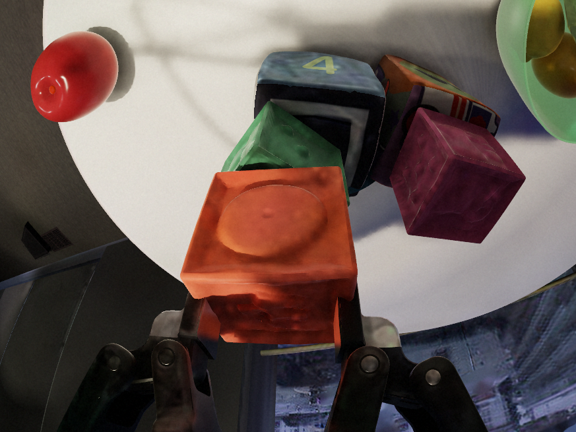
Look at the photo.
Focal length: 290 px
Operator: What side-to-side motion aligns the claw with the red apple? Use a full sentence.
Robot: In the left-right direction, the red apple is displaced from the claw by 157 millimeters left.
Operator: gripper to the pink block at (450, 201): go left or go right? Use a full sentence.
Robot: From the hand's current position, the pink block at (450, 201) is to the right.
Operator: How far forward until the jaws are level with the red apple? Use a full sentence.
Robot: Along the gripper's pointing direction, the red apple lies ahead of the fingertips by 98 millimeters.
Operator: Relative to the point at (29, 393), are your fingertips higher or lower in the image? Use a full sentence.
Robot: The fingertips are higher in the image.
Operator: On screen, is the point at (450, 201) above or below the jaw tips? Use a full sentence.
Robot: In the 2D image, the point at (450, 201) is above the jaw tips.
